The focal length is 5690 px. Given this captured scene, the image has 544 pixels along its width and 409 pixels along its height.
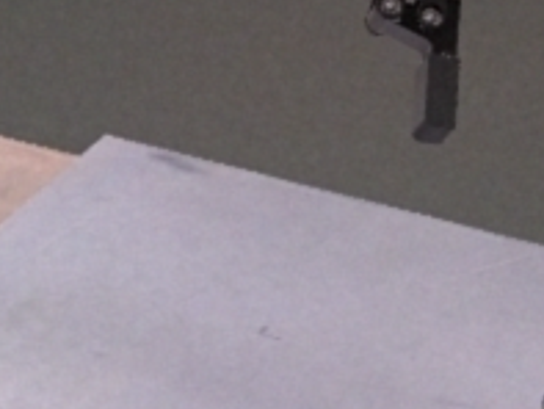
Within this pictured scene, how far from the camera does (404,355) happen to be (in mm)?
1671

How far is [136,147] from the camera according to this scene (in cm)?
178.5

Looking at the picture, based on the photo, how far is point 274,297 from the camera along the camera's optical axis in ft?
5.57

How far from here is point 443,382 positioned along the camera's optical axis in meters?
1.66

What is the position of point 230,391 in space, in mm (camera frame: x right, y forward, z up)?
(-12, 1642, -54)

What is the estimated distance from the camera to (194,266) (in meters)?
1.71

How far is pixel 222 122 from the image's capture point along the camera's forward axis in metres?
3.37

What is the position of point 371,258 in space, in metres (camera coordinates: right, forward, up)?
(0.030, 1.727, -0.016)

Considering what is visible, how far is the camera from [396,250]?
1734 mm

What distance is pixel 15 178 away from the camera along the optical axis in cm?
178.1

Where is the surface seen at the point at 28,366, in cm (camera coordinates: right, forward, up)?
(-7.0, 164.6, -4.7)

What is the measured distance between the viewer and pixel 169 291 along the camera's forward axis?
1.70m
